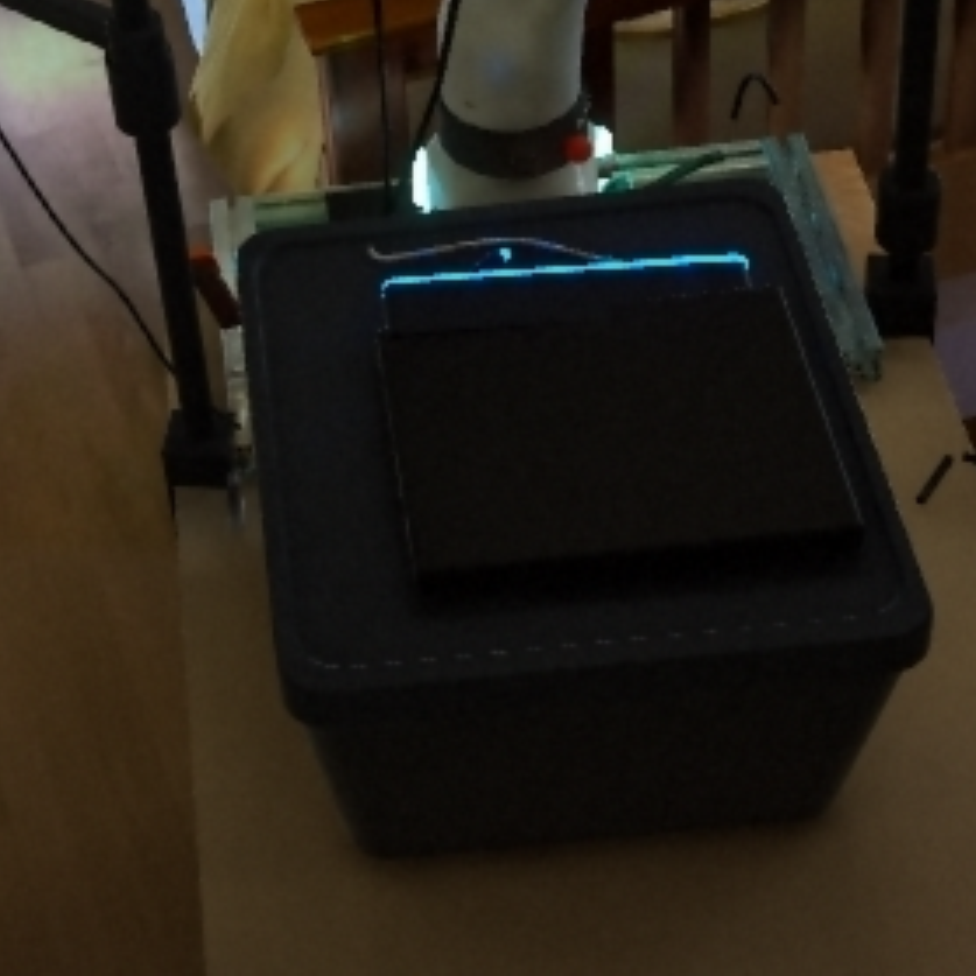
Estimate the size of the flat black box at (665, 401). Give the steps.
Actual size ≈ 27.3 cm
Edge pixels: (392, 430), (815, 386)
Size in pixels = √((815 − 392)² + (430 − 386)²) = 425 px
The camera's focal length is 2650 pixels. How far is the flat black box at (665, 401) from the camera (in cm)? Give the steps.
Distance = focal length × actual size ÷ size in pixels = 2650 × 27.3 ÷ 425 = 170.2 cm
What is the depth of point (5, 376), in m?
3.366
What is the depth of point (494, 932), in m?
1.726
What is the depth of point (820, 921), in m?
1.703
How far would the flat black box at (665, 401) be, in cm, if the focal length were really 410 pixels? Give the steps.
Distance = focal length × actual size ÷ size in pixels = 410 × 27.3 ÷ 425 = 26.3 cm
